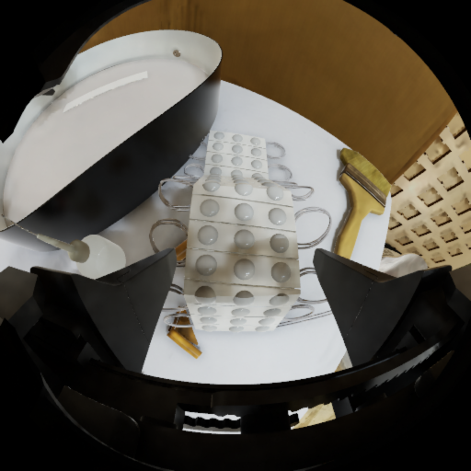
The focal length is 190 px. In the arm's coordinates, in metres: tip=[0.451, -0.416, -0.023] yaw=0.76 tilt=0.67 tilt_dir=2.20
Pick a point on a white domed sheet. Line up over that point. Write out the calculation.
White domed sheet: pixel (246, 227)
Spot straight below the gripper: (244, 260)
Offset right in the image: about 0.002 m
Offset up in the image: about 0.023 m
Image right, in the arm's axes = (cos(yaw), sin(yaw)) = (cos(0.76), sin(0.76)) = (0.725, 0.689)
Image up, in the arm's axes = (-sin(yaw), cos(yaw)) = (-0.689, 0.725)
Move = offset right * image right + offset up * image up = 0.002 * (0.725, 0.689) + 0.023 * (-0.689, 0.725) = (-0.014, 0.018) m
Goal = tip + move = (0.451, -0.416) + (-0.014, 0.018) = (0.437, -0.398) m
Length of the move = sqrt((-0.014)^2 + 0.018^2) = 0.023 m
Lined up to begin with (within 0.02 m)? 0.023 >= 0.02, so no
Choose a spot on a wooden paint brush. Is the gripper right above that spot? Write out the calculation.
Wooden paint brush: pixel (354, 178)
Spot straight below the gripper: (244, 260)
Offset right in the image: about 0.172 m
Offset up in the image: about 0.123 m
Image right, in the arm's axes = (cos(yaw), sin(yaw)) = (cos(0.76), sin(0.76)) = (0.725, 0.689)
Image up, in the arm's axes = (-sin(yaw), cos(yaw)) = (-0.689, 0.725)
Move = offset right * image right + offset up * image up = 0.172 * (0.725, 0.689) + 0.123 * (-0.689, 0.725) = (0.040, 0.208) m
Goal = tip + move = (0.451, -0.416) + (0.040, 0.208) = (0.491, -0.208) m
Length of the move = sqrt(0.040^2 + 0.208^2) = 0.212 m
Lined up (within 0.02 m)? 0.212 >= 0.02, so no
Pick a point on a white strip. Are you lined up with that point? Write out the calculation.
White strip: pixel (143, 75)
Spot straight below the gripper: (244, 260)
Offset right in the image: about -0.195 m
Offset up in the image: about 0.377 m
Image right, in the arm's axes = (cos(yaw), sin(yaw)) = (cos(0.76), sin(0.76)) = (0.725, 0.689)
Image up, in the arm's axes = (-sin(yaw), cos(yaw)) = (-0.689, 0.725)
Move = offset right * image right + offset up * image up = -0.195 * (0.725, 0.689) + 0.377 * (-0.689, 0.725) = (-0.401, 0.139) m
Goal = tip + move = (0.451, -0.416) + (-0.401, 0.139) = (0.050, -0.277) m
Length of the move = sqrt((-0.401)^2 + 0.139^2) = 0.424 m
Lined up (within 0.02 m)? 0.424 >= 0.02, so no
